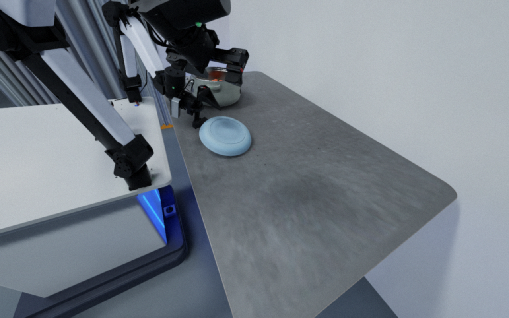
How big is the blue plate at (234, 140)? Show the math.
Physical size ≈ 19.0 cm
Edges: (199, 129), (251, 142)
Size in the image = √((251 - 199)² + (142 - 129)²) = 54 px
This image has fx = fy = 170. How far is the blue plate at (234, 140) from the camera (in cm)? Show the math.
Distance from the camera = focal length · physical size / size in the image = 170 · 19.0 / 54 = 59.8 cm
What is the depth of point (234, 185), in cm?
50.3
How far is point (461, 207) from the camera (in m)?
0.561
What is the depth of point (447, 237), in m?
0.614
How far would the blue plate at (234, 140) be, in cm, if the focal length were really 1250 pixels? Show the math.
Distance from the camera = focal length · physical size / size in the image = 1250 · 19.0 / 54 = 439.8 cm
